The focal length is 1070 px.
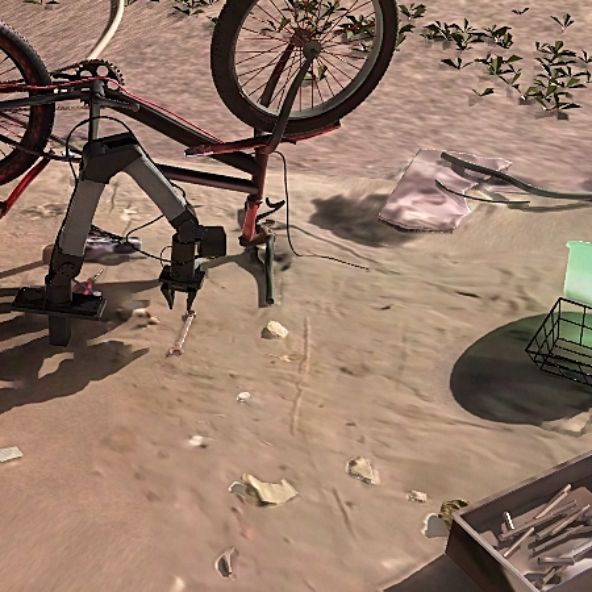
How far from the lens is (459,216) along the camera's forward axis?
10.795 feet

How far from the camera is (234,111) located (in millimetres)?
2723

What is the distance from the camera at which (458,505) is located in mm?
2202

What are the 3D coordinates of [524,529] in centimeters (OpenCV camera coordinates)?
(44.5, 45.6, 210.8)

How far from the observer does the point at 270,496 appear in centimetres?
219.5

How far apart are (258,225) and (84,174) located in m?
0.86

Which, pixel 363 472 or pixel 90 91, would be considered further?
pixel 90 91

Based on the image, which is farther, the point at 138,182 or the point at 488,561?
the point at 138,182

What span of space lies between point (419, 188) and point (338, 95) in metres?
0.67

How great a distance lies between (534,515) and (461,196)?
4.771 feet

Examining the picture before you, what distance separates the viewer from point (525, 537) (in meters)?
2.09

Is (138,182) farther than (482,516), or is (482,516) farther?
(138,182)

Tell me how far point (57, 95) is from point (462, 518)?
4.688 feet

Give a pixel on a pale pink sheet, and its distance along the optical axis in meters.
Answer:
[426, 208], 3.324 meters

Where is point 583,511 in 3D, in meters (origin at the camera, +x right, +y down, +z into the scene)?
(0.573, 0.429, 2.158)

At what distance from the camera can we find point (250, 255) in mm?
2985

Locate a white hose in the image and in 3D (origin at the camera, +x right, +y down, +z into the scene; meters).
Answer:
(99,46), at (-0.777, -0.985, 4.220)

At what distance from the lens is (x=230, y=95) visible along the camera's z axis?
8.794 feet

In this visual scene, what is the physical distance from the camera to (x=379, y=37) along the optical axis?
2771mm
